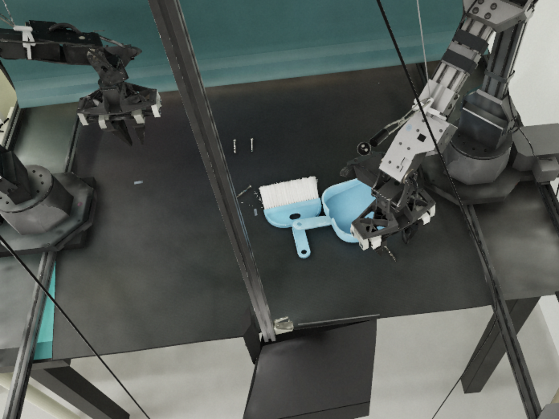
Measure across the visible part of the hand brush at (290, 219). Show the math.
Real size ≈ 9.9 cm
Edge pixels: (272, 224), (318, 214)
Size in pixels = √((318 - 272)² + (224 - 214)²) = 47 px
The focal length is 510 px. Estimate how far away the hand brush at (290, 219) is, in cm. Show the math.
Depth = focal length · real size / size in pixels = 510 · 9.9 / 47 = 107.4 cm
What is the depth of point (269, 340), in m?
0.937
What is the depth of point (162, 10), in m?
0.409
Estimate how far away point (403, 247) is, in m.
1.019
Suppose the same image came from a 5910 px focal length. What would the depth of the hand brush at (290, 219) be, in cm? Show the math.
Depth = focal length · real size / size in pixels = 5910 · 9.9 / 47 = 1244.9 cm
